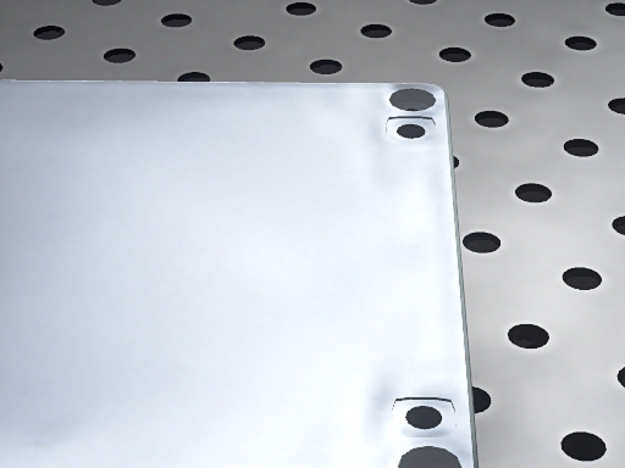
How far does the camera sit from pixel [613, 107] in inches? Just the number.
24.3
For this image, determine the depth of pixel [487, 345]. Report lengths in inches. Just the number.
19.6
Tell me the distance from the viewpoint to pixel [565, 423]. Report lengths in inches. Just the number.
18.4
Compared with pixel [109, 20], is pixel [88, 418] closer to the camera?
Yes.
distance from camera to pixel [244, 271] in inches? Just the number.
15.0
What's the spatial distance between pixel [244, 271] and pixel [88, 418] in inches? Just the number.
2.3
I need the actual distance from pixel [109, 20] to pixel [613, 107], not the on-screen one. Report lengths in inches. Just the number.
7.8
